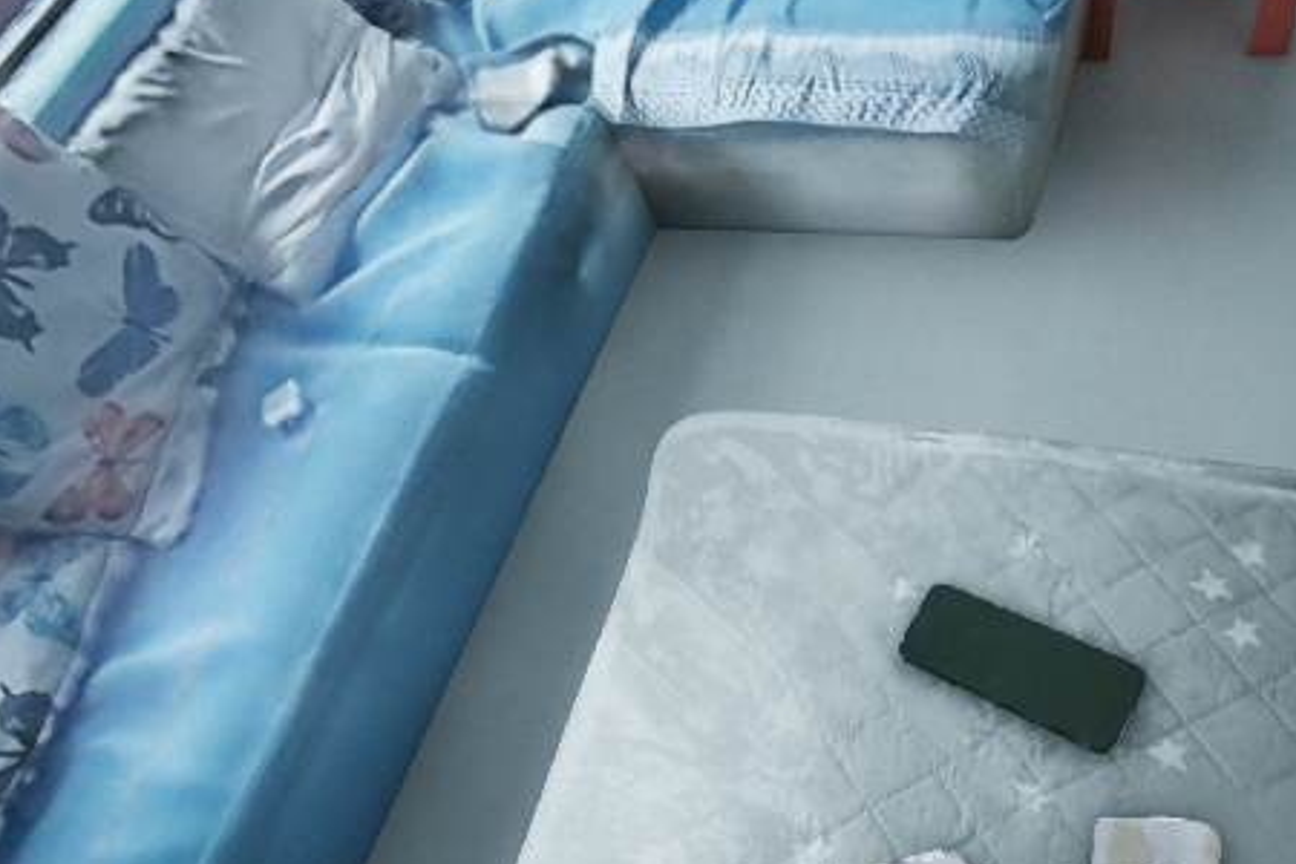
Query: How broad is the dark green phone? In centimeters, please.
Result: About 6.8cm.
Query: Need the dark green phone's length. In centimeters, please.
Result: That's around 15.6cm.
